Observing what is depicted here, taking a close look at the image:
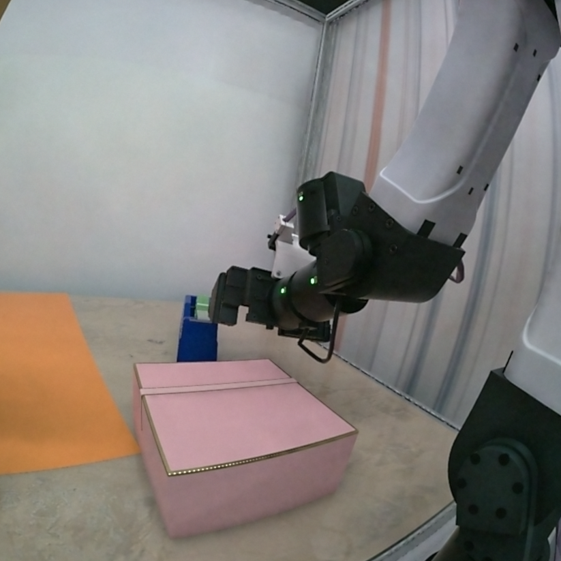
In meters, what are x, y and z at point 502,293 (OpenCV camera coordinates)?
(0.332, 0.016, 0.390)

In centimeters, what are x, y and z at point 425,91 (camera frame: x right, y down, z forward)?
(29.7, -38.5, 51.7)

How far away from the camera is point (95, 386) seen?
306 millimetres

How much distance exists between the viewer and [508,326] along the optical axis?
1.233 ft

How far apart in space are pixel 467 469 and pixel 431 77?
0.676m

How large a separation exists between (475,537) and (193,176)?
0.832m

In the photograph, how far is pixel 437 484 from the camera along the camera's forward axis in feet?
0.780

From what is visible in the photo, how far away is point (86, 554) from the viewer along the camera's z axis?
113 millimetres

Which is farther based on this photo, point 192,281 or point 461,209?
point 192,281

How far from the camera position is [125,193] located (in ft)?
2.268

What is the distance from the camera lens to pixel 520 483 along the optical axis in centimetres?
7.5

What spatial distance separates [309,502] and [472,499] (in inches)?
6.28

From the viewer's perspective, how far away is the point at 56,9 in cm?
46.3

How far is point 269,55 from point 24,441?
1.012 m

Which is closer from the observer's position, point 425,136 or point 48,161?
point 425,136

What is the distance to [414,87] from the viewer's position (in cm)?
54.2

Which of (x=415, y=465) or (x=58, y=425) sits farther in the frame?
(x=415, y=465)
